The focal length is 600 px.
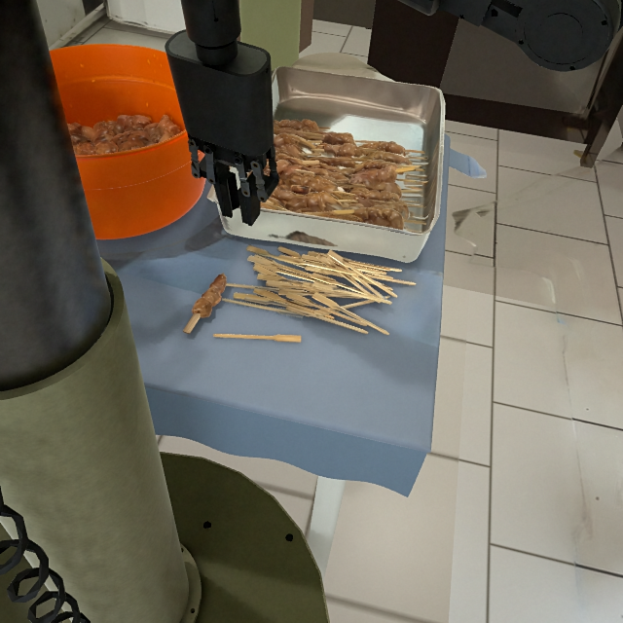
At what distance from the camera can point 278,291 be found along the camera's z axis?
30.48 inches

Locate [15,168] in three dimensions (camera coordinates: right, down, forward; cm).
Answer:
(-14.7, -7.1, 29.9)

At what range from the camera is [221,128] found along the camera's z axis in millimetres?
580

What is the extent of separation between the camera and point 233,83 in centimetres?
52.6

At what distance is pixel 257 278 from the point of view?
786 millimetres

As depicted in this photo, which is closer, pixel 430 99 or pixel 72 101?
pixel 72 101

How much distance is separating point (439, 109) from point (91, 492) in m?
0.841

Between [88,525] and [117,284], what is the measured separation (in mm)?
221

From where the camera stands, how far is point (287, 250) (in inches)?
32.80

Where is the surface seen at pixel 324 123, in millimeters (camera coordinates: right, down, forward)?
(23, -336, 1077)

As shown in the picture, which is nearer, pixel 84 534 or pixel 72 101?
pixel 84 534

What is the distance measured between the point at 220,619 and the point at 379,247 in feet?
1.865

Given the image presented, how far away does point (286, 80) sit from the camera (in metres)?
1.101

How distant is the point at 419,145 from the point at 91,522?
79.9 cm

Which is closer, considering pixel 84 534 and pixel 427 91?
pixel 84 534

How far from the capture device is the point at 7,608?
846 mm

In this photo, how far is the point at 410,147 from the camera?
1040 millimetres
